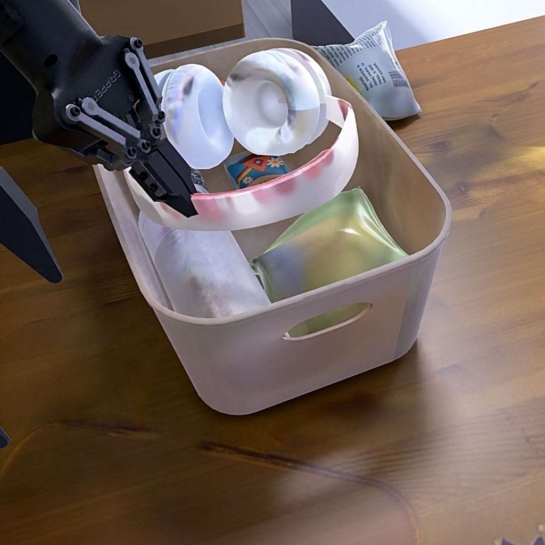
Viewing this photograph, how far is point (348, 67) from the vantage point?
2.300 feet

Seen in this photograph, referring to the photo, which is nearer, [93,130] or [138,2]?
[93,130]

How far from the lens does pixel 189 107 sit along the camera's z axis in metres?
0.544

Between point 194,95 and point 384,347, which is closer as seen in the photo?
point 384,347

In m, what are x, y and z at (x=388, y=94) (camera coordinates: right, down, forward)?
(0.116, -0.177, 0.704)

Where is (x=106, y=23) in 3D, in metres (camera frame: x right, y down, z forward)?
(-0.511, -0.765, 2.179)

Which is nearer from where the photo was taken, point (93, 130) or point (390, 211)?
point (93, 130)

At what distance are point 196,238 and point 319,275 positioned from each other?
0.312 feet

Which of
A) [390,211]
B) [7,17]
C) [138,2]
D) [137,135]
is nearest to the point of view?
[7,17]

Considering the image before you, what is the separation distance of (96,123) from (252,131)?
19.8cm

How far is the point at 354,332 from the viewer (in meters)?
0.464

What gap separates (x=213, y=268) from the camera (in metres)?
0.504

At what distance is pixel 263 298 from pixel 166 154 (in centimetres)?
12.0

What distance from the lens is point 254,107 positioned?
59.2 centimetres

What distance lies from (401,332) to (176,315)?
16.5cm

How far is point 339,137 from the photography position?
0.492 m

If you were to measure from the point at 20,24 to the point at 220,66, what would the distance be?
262 mm

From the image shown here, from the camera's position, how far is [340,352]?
0.475 meters

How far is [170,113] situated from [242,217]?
5.05 inches

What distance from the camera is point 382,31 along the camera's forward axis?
0.728 m

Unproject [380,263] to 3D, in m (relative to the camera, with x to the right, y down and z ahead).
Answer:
(0.078, -0.007, 0.508)

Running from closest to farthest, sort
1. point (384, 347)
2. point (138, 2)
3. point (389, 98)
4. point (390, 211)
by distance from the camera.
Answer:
1. point (384, 347)
2. point (390, 211)
3. point (389, 98)
4. point (138, 2)

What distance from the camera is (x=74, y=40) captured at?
40.2 centimetres
